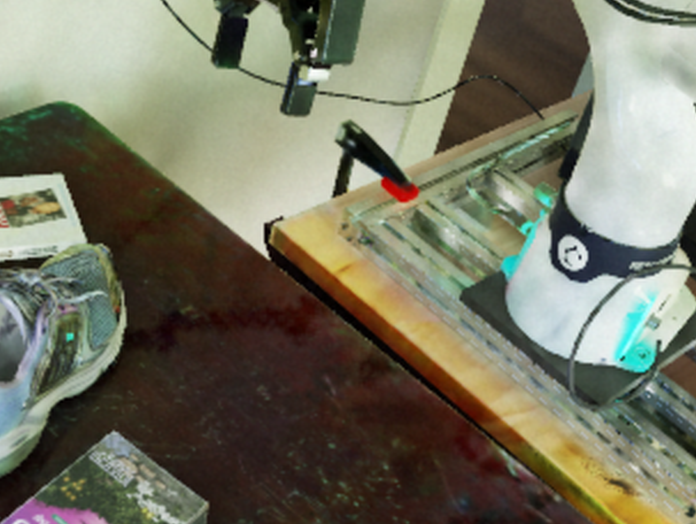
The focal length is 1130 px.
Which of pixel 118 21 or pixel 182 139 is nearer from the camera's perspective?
pixel 118 21

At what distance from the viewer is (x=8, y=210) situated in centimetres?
112.2

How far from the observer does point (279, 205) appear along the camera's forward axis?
1.961 meters

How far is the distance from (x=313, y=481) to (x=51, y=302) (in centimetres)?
26.9

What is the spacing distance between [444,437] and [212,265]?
298mm

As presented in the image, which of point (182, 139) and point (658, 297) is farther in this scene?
point (182, 139)

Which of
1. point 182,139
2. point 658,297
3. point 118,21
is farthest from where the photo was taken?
point 182,139

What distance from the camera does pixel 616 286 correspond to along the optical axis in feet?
3.414

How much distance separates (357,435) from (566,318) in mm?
237

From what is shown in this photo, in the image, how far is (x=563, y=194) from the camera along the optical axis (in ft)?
3.536

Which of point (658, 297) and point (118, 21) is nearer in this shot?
point (658, 297)

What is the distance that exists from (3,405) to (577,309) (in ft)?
1.761

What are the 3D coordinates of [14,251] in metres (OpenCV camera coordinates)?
(-0.322, -0.010, 1.090)

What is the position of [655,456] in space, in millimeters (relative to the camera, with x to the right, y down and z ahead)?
(285, 180, 1051)

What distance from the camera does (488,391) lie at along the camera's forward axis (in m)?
1.122

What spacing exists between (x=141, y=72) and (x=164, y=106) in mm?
85

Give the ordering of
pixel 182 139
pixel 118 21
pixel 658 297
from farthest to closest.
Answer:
1. pixel 182 139
2. pixel 118 21
3. pixel 658 297

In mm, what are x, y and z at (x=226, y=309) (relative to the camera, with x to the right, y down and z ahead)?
(-120, 46, 1110)

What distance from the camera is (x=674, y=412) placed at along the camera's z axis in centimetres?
110.6

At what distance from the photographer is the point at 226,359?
1.059 meters

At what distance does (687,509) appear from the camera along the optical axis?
104.0 cm

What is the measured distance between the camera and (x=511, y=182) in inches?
53.23

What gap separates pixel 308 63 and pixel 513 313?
471 millimetres
